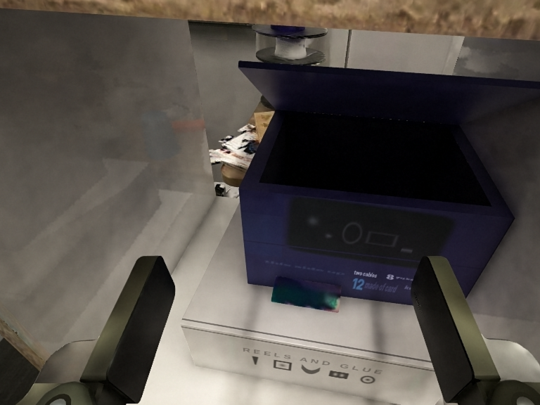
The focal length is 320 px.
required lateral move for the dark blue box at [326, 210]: right
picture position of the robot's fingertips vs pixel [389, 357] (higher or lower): higher
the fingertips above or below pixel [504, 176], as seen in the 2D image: below
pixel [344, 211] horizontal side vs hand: right
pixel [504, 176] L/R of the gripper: right
